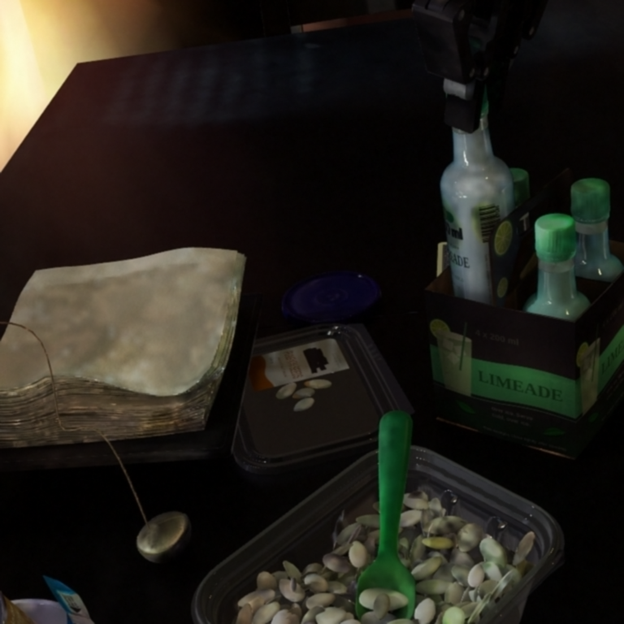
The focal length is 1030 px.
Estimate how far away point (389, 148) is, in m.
1.23
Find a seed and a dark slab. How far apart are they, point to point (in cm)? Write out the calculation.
Seed: pixel (454, 525), depth ≈ 61.4 cm
Dark slab: pixel (231, 400), depth ≈ 76.3 cm
Difference in the image plane ≈ 15.8 cm
Depth difference = 76.3 - 61.4 = 14.9 cm
Distance = √(difference in the image plane² + depth difference²) = √(15.8² + 14.9²) = 21.7 cm
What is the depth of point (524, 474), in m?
0.70
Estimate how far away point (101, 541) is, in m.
0.71
